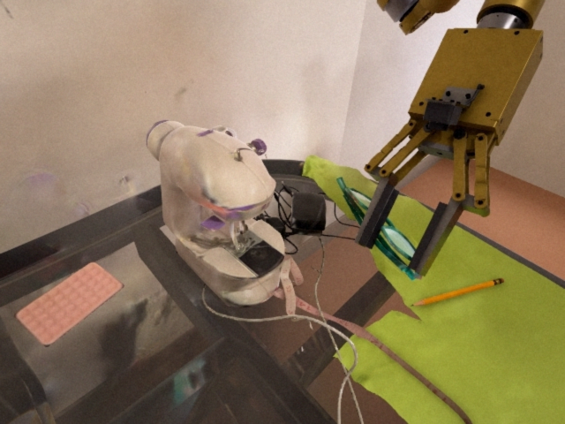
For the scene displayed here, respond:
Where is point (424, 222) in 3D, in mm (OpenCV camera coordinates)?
(226, 16, 550)

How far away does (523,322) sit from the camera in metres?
0.419

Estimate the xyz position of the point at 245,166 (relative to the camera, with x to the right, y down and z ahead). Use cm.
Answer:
(-3.5, -4.3, 32.7)

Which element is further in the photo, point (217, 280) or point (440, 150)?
point (217, 280)

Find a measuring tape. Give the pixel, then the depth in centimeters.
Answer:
(361, 333), 39.4 centimeters

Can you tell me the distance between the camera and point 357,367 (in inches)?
14.36

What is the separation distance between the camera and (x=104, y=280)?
438 millimetres

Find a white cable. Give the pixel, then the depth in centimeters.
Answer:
[308, 318], 31.3 centimeters

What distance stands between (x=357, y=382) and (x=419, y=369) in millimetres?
71

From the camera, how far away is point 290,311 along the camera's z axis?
38.8cm

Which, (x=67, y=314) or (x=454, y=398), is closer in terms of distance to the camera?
(x=454, y=398)

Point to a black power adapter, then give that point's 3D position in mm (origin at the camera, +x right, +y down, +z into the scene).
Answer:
(311, 206), at (44, -9, 526)

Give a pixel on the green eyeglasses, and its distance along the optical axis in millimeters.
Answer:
(393, 234), 353 millimeters

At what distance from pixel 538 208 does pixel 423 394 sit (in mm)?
1870

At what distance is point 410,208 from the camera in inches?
22.31

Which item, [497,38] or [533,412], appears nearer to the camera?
[497,38]

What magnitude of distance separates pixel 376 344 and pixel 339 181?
7.47 inches

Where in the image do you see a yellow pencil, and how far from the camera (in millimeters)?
(460, 292), 442 millimeters

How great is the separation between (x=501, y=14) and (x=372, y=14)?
755 millimetres

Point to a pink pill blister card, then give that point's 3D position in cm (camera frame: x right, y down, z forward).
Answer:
(55,320), at (-26.0, 12.4, 39.3)

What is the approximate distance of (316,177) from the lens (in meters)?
0.620

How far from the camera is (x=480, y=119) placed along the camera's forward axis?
0.305 meters

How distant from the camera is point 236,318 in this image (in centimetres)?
38.0
